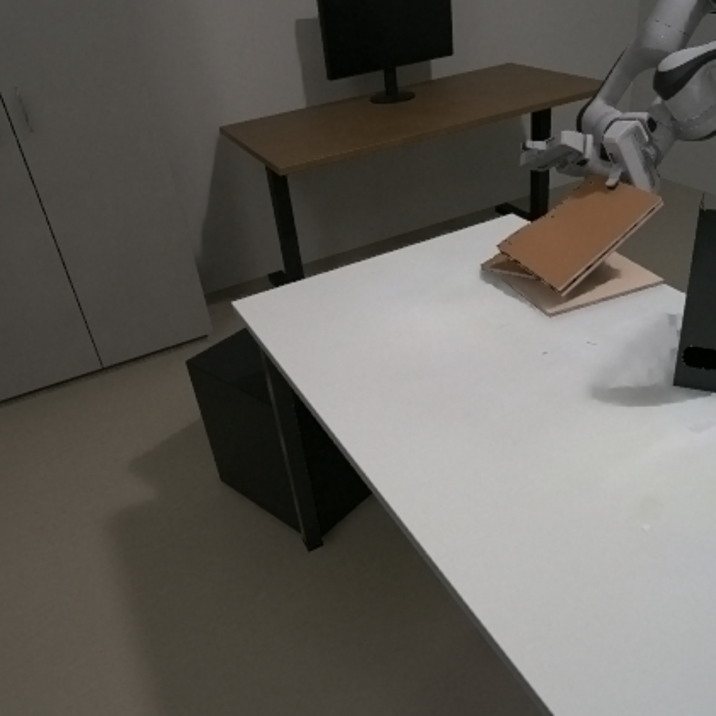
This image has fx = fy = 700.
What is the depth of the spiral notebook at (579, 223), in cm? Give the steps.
Actual size ≈ 26.7 cm
Endpoints: (528, 268), (626, 183)
Size in pixels = sqrt((626 - 528)^2 + (268 - 183)^2) = 130 px
Distance from the camera = focal length * actual size / size in pixels = 700 * 26.7 / 130 = 143.8 cm
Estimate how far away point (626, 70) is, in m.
1.749
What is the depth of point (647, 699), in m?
0.699
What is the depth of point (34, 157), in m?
2.282
